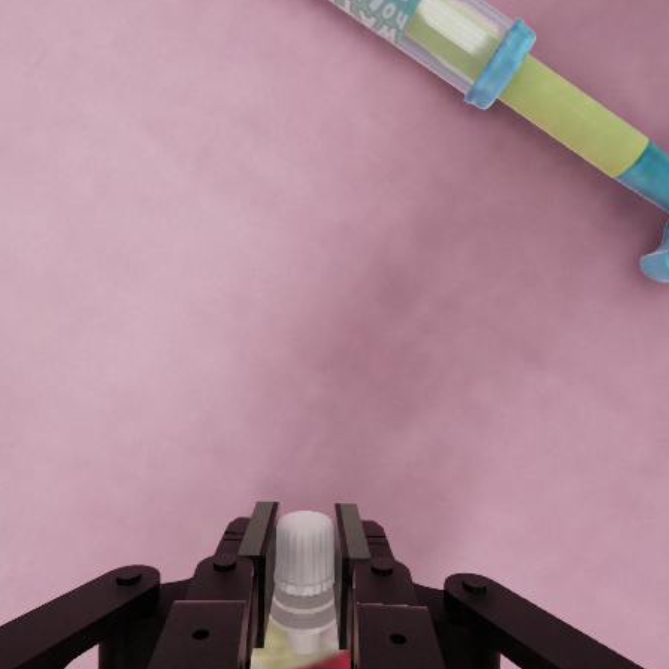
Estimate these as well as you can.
I want to know how far pixel (483,653) is from the camera. Tell me briefly.
Answer: 9.2 cm or so.
which one is more distant pixel (299,632) or pixel (562,651)
Tell me briefly.
Answer: Farther: pixel (299,632)
Give me the range from the camera to pixel (175,608). Tell me briefly.
Answer: It's about 7.7 cm away.
Check if pixel (20,654) is closer to camera than pixel (363,553).
Answer: yes
Give the depth of pixel (347,602) relative to the camera. Tell me briefly.
Answer: I'd estimate 11.0 cm.
